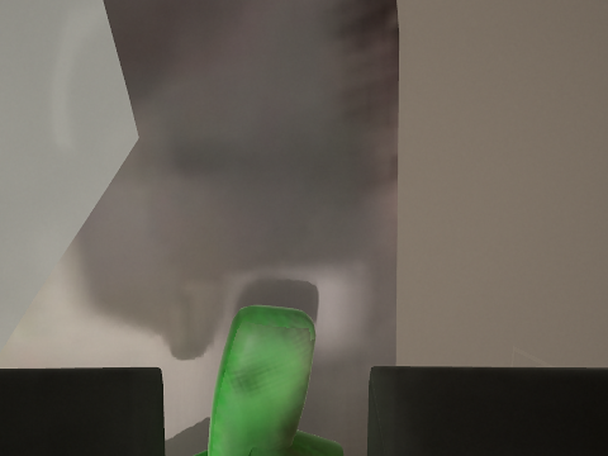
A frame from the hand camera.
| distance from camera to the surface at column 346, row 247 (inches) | 3 |
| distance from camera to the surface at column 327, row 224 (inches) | 3 |
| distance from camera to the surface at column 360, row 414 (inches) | 4 |
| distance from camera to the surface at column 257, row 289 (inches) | 3 |
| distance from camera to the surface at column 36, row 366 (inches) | 3 |
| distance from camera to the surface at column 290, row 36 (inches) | 3 |
